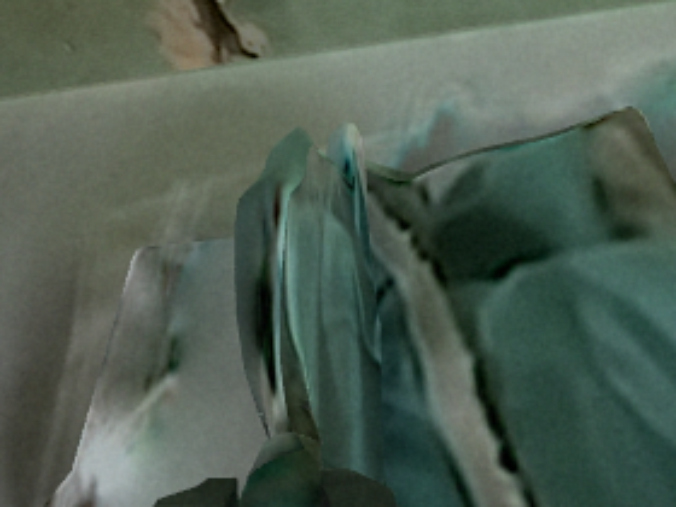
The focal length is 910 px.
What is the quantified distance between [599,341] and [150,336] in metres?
0.116

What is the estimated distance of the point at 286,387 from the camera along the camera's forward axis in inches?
5.20

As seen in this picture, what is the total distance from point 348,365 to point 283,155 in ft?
0.156

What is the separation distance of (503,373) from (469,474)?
0.022 metres

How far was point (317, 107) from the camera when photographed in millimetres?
291

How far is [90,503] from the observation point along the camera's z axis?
228 mm

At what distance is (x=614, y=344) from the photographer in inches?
7.37

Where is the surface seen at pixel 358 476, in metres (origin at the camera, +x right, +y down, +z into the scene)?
(0.002, 0.027, 0.113)

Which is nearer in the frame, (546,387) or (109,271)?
(546,387)

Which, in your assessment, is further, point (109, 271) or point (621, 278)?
point (109, 271)

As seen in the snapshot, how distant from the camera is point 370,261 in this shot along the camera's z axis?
21.6 cm

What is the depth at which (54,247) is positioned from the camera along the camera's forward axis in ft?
1.020

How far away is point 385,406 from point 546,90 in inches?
4.33

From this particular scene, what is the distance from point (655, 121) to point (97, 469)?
169mm

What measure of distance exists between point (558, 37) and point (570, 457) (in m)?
0.134

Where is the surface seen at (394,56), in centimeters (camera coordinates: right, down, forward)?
(1.8, -6.3, 28.7)

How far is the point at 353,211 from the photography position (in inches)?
8.32

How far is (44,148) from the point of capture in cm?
33.6

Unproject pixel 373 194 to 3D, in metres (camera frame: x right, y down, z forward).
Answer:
(0.008, -0.015, 0.225)

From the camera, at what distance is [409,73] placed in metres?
0.282

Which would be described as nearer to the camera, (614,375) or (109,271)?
(614,375)
